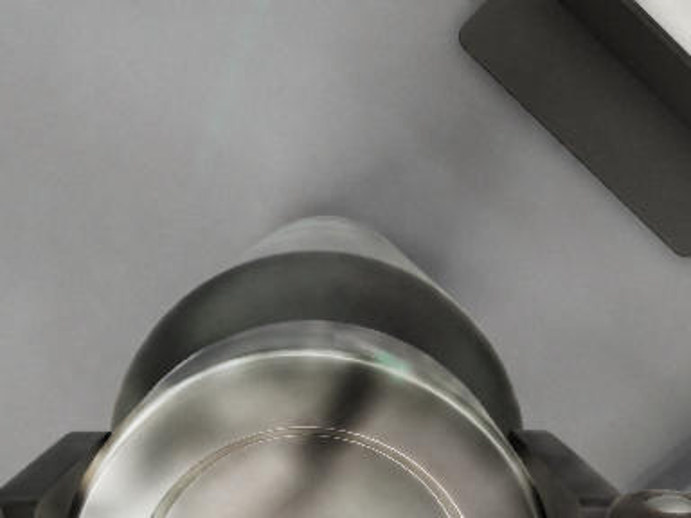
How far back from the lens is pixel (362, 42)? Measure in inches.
14.5 inches.
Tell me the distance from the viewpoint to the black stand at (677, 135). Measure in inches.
14.6 inches.
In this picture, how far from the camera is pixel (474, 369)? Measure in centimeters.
14.7 centimeters.
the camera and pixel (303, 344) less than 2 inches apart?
No.
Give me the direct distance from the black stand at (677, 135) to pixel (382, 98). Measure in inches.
4.6 inches.
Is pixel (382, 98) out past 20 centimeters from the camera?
Yes.
